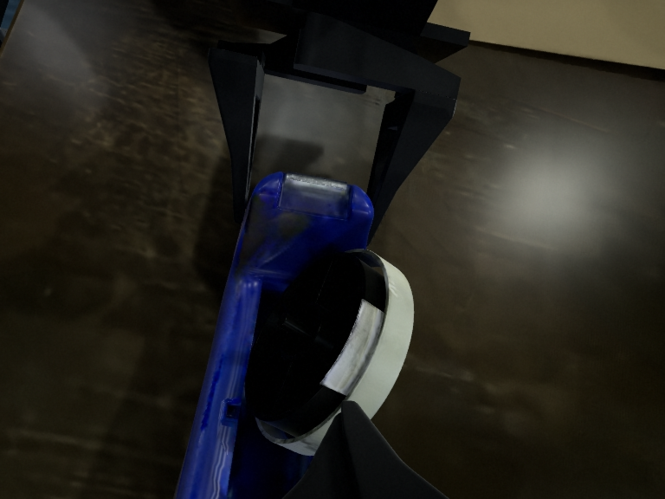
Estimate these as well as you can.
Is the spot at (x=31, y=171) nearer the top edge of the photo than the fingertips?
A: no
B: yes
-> B
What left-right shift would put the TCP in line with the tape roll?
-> 14 mm to the left
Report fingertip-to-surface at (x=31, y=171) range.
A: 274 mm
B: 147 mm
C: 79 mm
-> A
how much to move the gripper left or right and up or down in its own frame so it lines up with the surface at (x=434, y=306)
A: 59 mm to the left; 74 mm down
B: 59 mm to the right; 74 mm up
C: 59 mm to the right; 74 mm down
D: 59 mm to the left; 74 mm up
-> C
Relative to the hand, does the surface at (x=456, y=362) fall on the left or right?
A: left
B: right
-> B
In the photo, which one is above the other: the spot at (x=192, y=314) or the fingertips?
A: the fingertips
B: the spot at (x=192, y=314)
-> B
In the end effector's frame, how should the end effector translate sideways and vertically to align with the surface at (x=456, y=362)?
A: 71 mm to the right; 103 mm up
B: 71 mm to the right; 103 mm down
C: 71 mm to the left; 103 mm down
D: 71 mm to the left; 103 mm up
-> B
